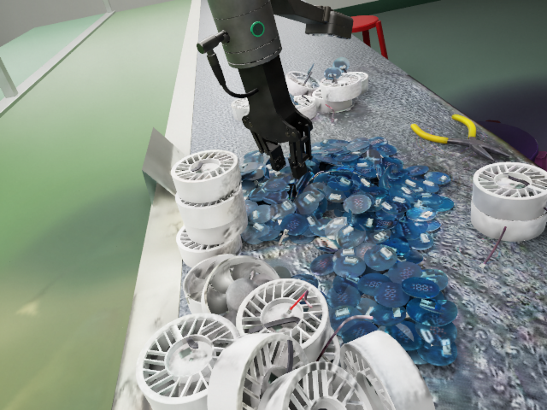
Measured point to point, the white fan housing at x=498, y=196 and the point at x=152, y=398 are 36.8 cm apart.
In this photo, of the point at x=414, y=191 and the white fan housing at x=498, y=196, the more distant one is the point at x=414, y=191.
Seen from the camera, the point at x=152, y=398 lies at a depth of 28.2 cm.
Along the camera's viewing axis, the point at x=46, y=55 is 184.5 cm out.
